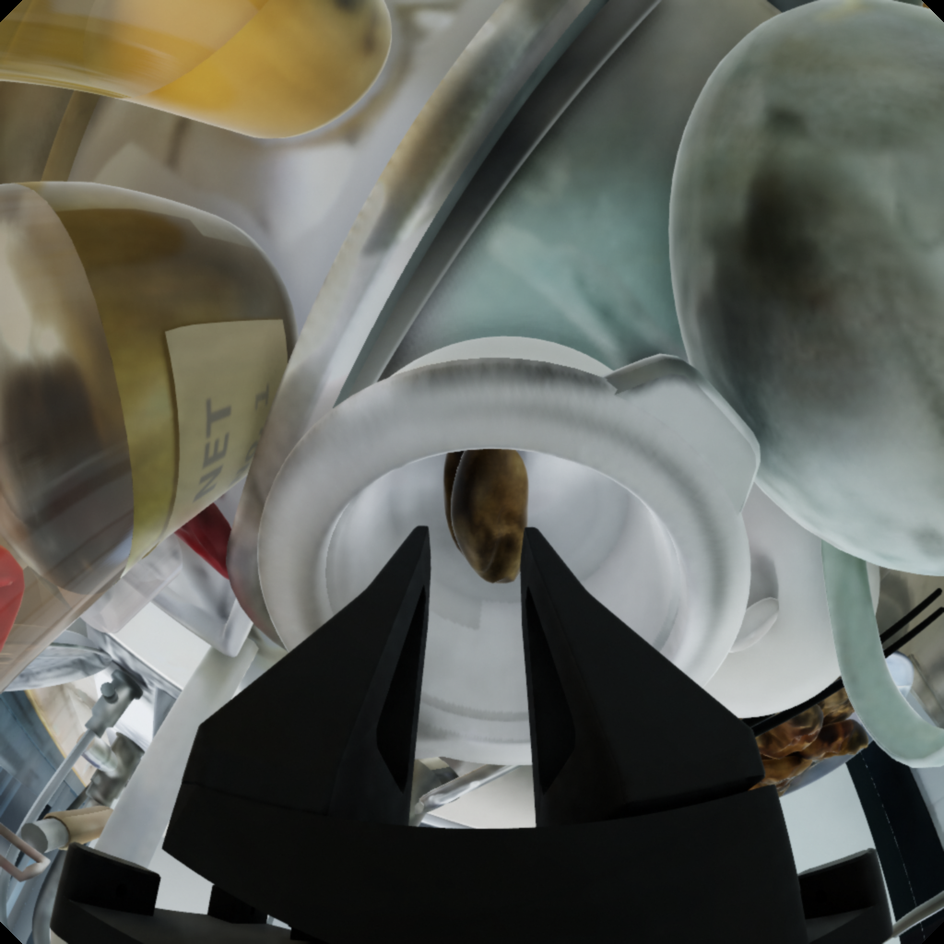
Question: The surface at <100, 146> within 10 centimetres of the fingers' ends? Reply YES or NO.
Answer: NO.

Question: How far must the end effector move forward until its tips are level with the surface at <447, 7>? Measure in cm. No need to be exact. Spell it out.
Answer: Seven centimetres.

Question: Determine if the end effector, advanced 14 centimetres along its pointing direction, would still be short of the surface at <286, 213>. Reply YES or NO.
Answer: NO.

